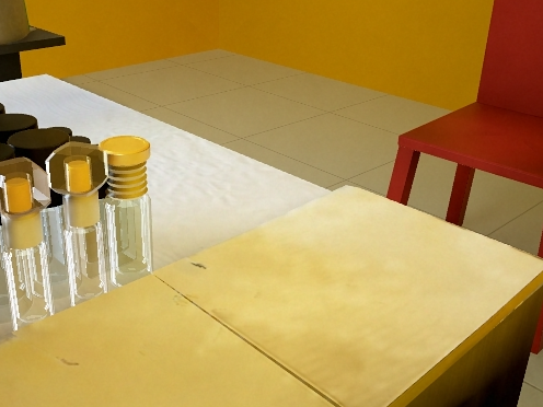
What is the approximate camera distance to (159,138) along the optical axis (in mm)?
627

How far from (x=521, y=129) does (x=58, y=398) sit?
1.756 metres

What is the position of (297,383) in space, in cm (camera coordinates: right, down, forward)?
(1.2, 8.3, 31.1)

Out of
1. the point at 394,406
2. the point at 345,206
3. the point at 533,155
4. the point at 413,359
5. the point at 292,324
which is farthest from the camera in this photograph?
the point at 533,155

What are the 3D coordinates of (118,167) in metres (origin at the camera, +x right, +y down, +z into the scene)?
(-0.083, -0.019, 0.362)

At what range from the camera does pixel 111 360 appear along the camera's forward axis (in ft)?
1.050

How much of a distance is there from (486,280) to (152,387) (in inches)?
8.22

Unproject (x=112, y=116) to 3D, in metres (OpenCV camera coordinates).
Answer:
(-0.163, -0.089, 0.678)

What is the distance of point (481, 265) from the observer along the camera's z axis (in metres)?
0.416

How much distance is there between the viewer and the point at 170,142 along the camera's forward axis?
0.617 m

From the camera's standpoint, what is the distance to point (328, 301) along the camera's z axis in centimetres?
37.3

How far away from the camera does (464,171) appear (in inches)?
84.63

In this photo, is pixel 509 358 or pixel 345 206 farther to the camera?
pixel 345 206

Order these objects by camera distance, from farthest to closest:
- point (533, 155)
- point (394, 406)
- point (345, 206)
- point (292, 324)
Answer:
point (533, 155) → point (345, 206) → point (292, 324) → point (394, 406)

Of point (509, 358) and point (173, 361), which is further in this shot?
point (509, 358)

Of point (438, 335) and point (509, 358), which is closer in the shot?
point (438, 335)

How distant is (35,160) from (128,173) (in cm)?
4.9

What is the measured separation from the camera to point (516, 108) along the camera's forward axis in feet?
6.485

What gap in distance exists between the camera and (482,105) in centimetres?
203.3

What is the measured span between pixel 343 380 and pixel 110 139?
0.182 m

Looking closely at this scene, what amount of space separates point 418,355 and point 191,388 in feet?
0.373

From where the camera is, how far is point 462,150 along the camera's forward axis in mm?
1679

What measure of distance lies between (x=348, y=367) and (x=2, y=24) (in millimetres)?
759
